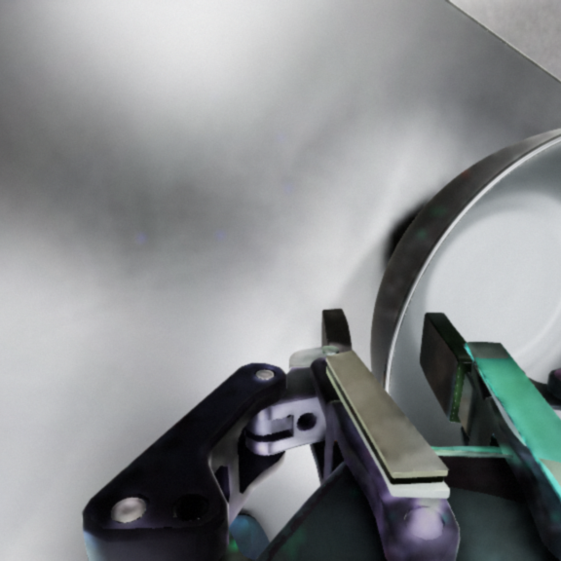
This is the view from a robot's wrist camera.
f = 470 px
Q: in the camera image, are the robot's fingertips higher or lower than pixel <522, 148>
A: Lower.
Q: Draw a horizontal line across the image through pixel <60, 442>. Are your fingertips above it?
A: Yes.
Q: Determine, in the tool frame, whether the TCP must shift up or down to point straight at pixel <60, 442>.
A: Down.
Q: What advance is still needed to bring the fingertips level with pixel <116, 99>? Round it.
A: 3 cm.
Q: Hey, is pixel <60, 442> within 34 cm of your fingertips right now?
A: Yes.
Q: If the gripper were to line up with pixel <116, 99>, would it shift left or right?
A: Left.
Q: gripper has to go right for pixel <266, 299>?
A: No.
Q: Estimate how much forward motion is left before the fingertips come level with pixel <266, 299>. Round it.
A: 4 cm.
